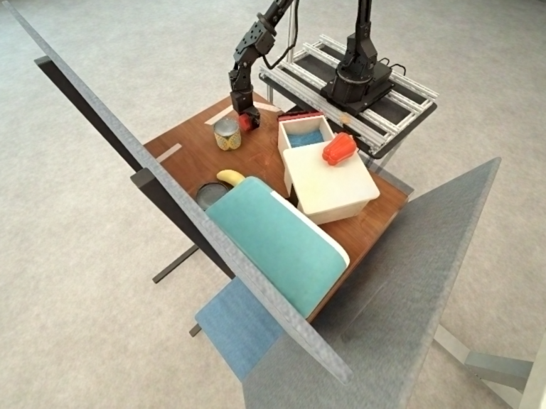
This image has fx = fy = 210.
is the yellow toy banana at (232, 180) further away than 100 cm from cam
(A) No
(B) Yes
A
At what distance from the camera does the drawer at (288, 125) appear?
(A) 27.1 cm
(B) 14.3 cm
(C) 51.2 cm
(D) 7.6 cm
C
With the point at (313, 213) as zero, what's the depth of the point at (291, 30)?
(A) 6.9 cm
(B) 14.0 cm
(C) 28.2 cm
C
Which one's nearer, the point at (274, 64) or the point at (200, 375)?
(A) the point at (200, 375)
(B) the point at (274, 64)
B
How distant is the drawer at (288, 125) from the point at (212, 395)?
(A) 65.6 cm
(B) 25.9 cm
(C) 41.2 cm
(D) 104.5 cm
D
